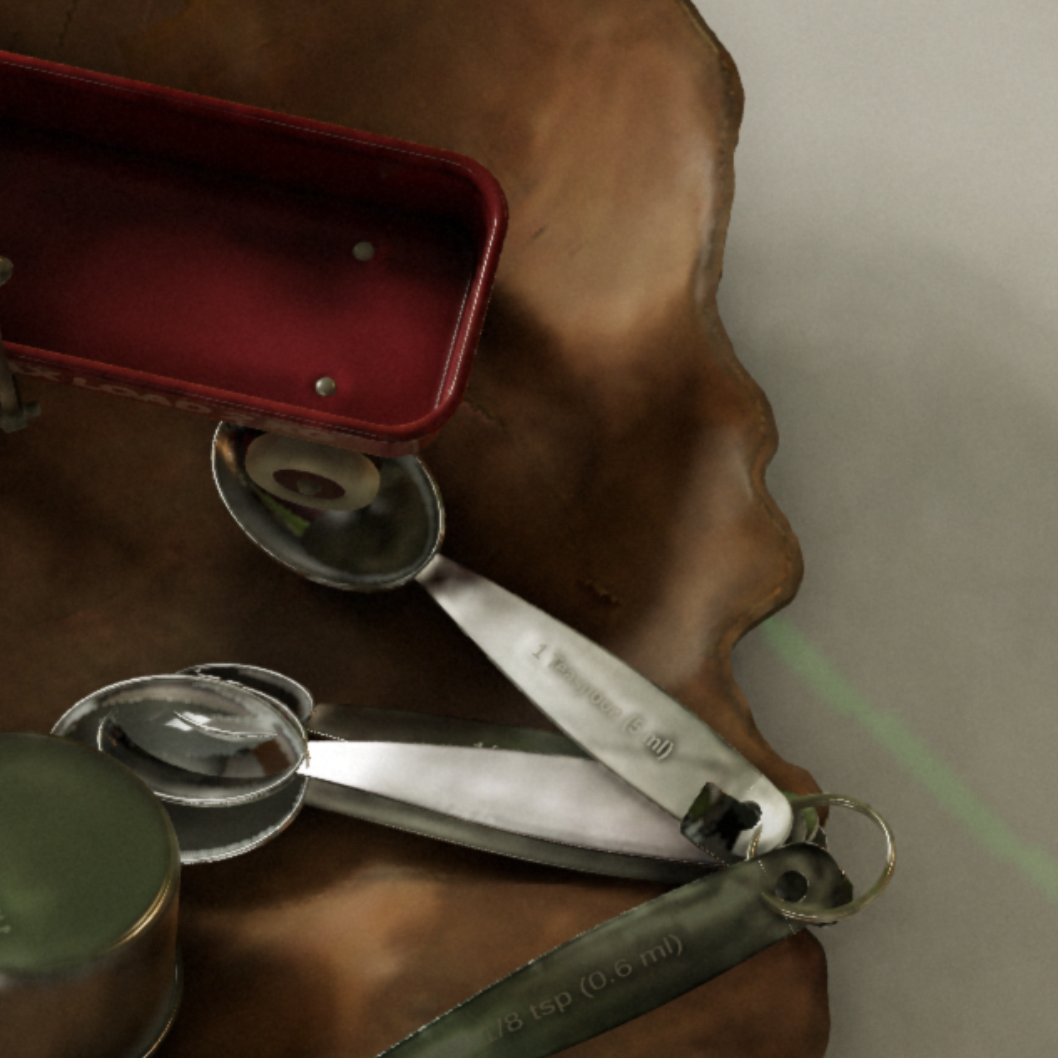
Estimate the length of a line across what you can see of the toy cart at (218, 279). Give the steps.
Actual span: about 5.0 cm
Edges: (188, 413), (257, 107)
Apparent span = sqrt((257 - 188)^2 + (413 - 107)^2) = 314 px
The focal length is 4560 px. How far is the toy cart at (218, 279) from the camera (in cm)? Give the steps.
Depth = focal length * actual span / apparent span = 4560 * 5.0 / 314 = 72.6 cm
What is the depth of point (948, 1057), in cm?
71.8
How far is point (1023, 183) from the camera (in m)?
0.795
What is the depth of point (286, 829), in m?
0.718
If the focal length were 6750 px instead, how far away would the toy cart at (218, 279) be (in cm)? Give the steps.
Depth = focal length * actual span / apparent span = 6750 * 5.0 / 314 = 107.5 cm
